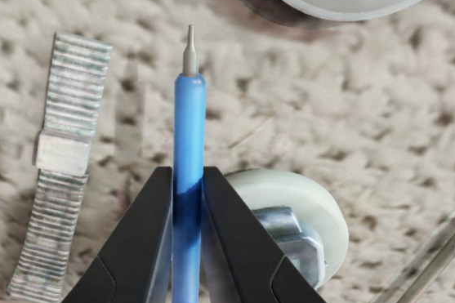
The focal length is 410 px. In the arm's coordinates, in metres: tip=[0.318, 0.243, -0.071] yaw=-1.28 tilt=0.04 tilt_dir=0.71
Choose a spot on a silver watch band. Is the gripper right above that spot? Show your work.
Silver watch band: at (89, 57)
Where the gripper would land: (182, 136)
Gap right in the image ≈ -0.025 m
Gap up in the image ≈ 0.027 m
Image right, in the arm's axes = (cos(yaw), sin(yaw)) = (cos(-1.28), sin(-1.28)) = (0.287, -0.958)
Image up, in the arm's axes = (-sin(yaw), cos(yaw)) = (0.958, 0.287)
Move = gap right × image right + gap up × image up = -0.025 × (0.287, -0.958) + 0.027 × (0.958, 0.287) = (0.019, 0.032) m
Goal = tip + move = (0.318, 0.243) + (0.019, 0.032) = (0.337, 0.275) m
Length of the move = √(0.019² + 0.032²) = 0.037 m
Lined up (within 0.02 m)? 0.037 ≥ 0.02, so no
